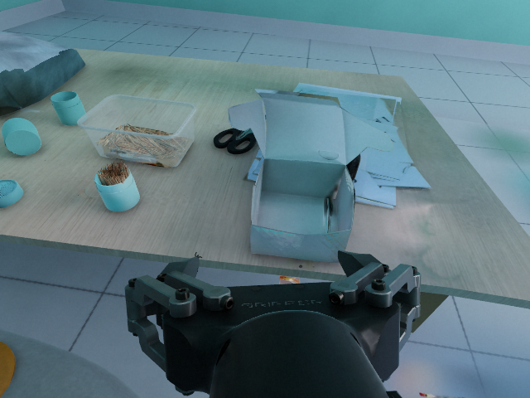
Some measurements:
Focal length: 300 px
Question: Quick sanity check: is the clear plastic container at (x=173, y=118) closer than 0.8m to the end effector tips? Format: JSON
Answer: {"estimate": true}

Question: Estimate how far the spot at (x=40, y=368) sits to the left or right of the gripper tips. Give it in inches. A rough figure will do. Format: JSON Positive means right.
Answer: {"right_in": -10}

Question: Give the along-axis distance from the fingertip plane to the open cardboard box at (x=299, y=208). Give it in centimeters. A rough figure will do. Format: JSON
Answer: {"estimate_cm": 23}

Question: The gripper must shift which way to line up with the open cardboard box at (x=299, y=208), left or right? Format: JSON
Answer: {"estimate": "right"}

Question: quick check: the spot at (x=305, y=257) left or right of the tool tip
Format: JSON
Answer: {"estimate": "right"}

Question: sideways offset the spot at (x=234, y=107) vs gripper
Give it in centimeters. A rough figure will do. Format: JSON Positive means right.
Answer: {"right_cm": -4}

